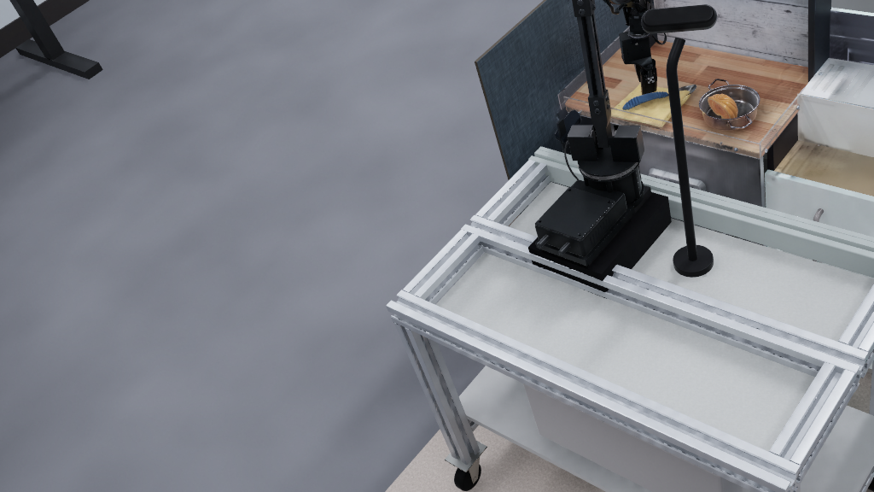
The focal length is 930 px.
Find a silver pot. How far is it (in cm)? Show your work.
Position in the image: (749, 102)
Endpoints: (700, 98), (756, 114)
Apparent size = √((756 - 700)² + (114 - 98)²) = 58 px
Physical size ≈ 9.7 cm
Depth = focal length × physical size / apparent size = 930 × 9.7 / 58 = 155.5 cm
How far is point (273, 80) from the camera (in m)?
3.191
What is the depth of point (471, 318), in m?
1.475
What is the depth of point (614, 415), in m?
1.235
